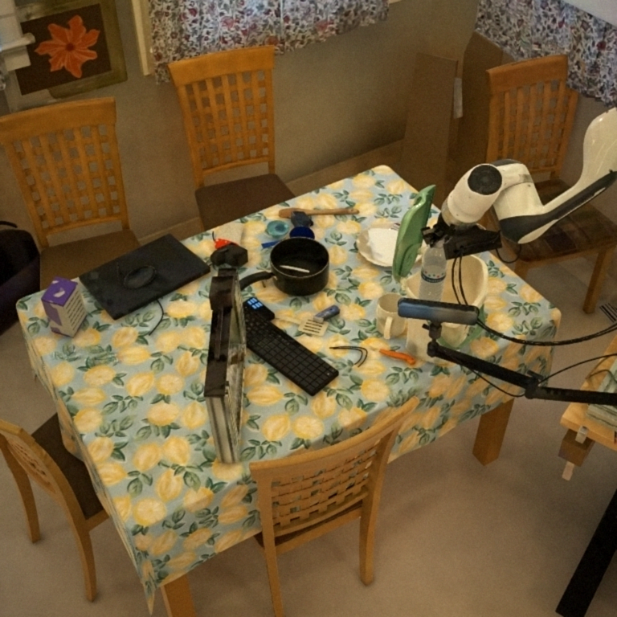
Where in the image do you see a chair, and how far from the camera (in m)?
[278, 536], 2.210 m

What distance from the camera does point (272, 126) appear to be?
330.1 centimetres

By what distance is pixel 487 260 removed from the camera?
2544 millimetres

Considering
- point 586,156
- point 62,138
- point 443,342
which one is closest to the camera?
point 586,156

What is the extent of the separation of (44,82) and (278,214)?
3.281 feet

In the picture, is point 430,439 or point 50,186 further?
point 50,186

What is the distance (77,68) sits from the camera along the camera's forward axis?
2939 mm

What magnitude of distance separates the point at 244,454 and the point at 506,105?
1.821 meters

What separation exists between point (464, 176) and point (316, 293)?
2.712 ft

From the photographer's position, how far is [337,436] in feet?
6.870

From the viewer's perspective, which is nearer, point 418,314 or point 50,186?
point 418,314

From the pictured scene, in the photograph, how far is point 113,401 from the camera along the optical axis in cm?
214.6

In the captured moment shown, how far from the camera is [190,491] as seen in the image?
1.948 meters

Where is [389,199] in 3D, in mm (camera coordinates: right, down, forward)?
(277, -373, 2769)

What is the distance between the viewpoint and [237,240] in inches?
101.59

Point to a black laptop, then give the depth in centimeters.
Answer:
(104, 286), 243.6 centimeters

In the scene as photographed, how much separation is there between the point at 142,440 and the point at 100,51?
5.220 feet

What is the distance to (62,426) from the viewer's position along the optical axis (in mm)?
2299

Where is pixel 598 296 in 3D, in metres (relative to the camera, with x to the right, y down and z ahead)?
(1.209, -0.052, 3.363)
